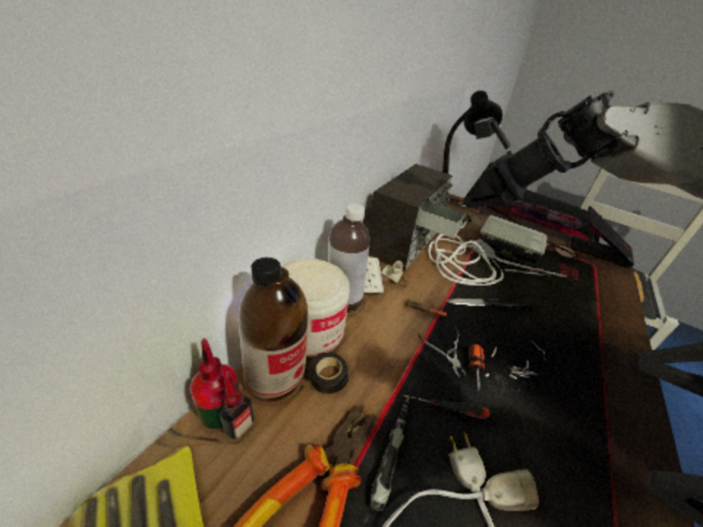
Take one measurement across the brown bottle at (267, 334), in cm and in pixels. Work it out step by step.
Real span ≈ 7.4 cm
Opposite edges: (240, 334), (307, 334)
Span in the image = 307 - 240 = 67 px
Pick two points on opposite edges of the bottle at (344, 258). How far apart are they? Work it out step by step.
Real span ≈ 6.3 cm
Opposite edges: (328, 258), (367, 258)
Span in the image = 367 - 328 = 39 px
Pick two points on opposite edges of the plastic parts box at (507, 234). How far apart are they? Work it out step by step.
Real span ≈ 15.4 cm
Opposite edges: (483, 226), (544, 248)
Span in the image = √((544 - 483)² + (248 - 226)²) = 65 px
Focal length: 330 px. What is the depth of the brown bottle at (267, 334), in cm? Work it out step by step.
Depth = focal length × real span / span in the image = 330 × 7.4 / 67 = 36.4 cm
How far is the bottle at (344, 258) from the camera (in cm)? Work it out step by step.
Depth = focal length × real span / span in the image = 330 × 6.3 / 39 = 53.3 cm
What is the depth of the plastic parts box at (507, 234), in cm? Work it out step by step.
Depth = focal length × real span / span in the image = 330 × 15.4 / 65 = 78.2 cm
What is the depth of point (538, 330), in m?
0.637
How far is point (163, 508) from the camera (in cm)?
33.2
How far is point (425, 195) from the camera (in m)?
0.680
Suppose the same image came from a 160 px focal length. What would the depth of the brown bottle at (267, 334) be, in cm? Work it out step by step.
Depth = focal length × real span / span in the image = 160 × 7.4 / 67 = 17.7 cm
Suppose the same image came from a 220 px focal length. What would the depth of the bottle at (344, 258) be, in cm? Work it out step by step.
Depth = focal length × real span / span in the image = 220 × 6.3 / 39 = 35.5 cm
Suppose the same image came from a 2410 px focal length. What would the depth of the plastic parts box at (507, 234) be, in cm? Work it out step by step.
Depth = focal length × real span / span in the image = 2410 × 15.4 / 65 = 571.0 cm
